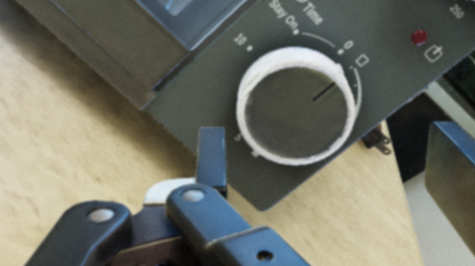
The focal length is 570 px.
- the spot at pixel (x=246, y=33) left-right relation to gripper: Left
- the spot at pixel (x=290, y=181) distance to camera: 0.235m
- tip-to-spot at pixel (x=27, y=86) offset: Left by 0.103m, up by 0.002m, forward by 0.052m
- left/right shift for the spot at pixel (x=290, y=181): Left by 0.002m
